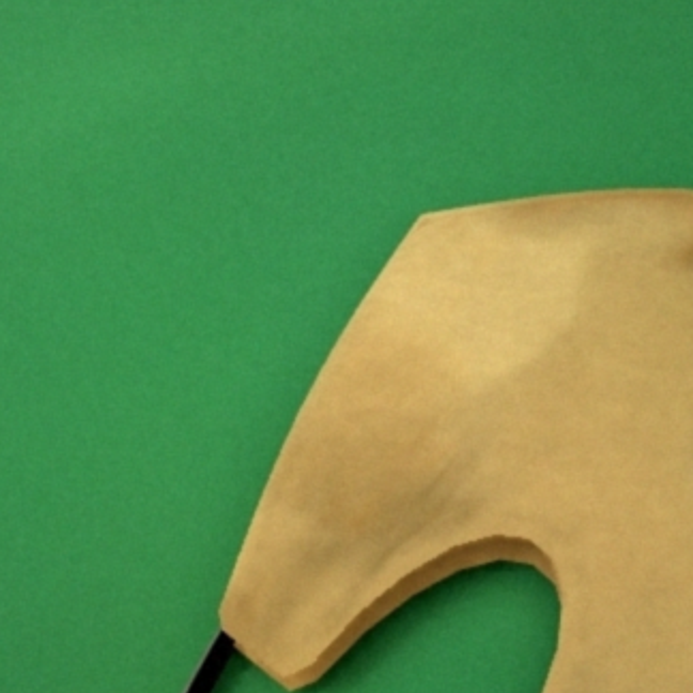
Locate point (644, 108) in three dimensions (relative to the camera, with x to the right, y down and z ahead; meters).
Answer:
(0.057, -0.046, 0.227)

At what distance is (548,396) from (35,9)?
0.650 feet

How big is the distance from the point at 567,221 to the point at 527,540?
0.066m

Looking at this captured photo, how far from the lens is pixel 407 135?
235 mm

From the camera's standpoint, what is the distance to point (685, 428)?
15.5 cm

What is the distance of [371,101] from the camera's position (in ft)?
0.811

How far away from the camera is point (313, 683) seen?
0.482ft

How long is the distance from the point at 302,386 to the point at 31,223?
0.078 m

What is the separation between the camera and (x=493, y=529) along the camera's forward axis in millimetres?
150

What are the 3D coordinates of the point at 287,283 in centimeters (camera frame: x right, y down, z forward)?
(-1.0, -1.1, 20.8)

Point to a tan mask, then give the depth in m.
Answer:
[642, 443], 0.154 m

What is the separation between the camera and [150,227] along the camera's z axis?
0.229 metres

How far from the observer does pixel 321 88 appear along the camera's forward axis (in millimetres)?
254

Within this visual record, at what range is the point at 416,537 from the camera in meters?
0.151
